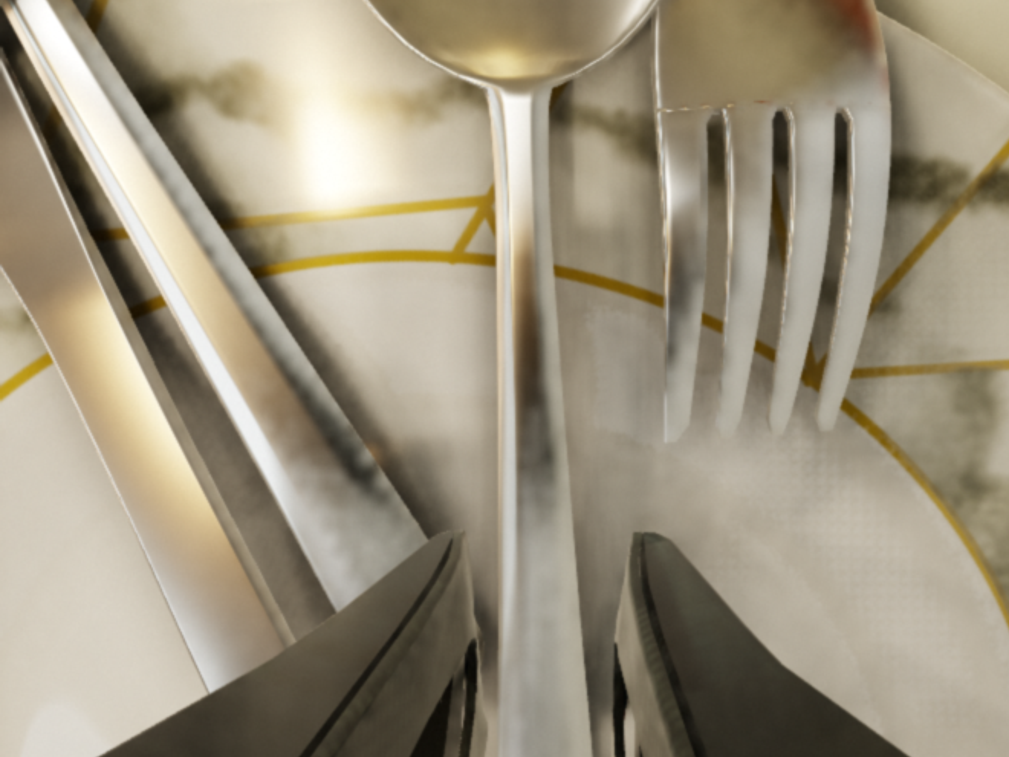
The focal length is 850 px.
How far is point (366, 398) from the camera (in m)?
0.116
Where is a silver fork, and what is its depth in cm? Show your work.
Pixel: (752, 55)
Edges: (656, 136), (891, 127)
Size in pixels = sqrt((891 - 656)**2 + (136 - 127)**2) = 235 px
Real size ~ 2.5 cm
Distance from the camera = focal length * real size / size in pixels = 850 * 2.5 / 235 = 9.0 cm
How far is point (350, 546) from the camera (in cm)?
11.4
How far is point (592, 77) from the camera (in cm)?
9.6
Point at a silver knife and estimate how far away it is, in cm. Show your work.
Pixel: (32, 217)
Edges: (67, 388), (146, 349)
Size in pixels = sqrt((146 - 67)**2 + (388 - 349)**2) = 88 px
Real size ~ 1.0 cm
Distance from the camera = focal length * real size / size in pixels = 850 * 1.0 / 88 = 9.7 cm
